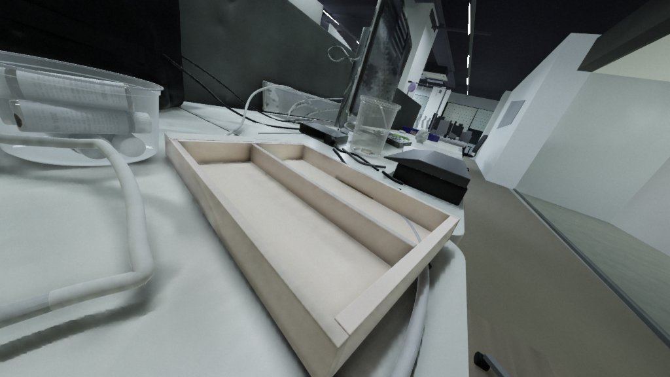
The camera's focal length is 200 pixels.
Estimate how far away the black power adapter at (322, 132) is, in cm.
61.2
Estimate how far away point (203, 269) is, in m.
0.12
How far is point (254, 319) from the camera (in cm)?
10.0
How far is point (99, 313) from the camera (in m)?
0.09
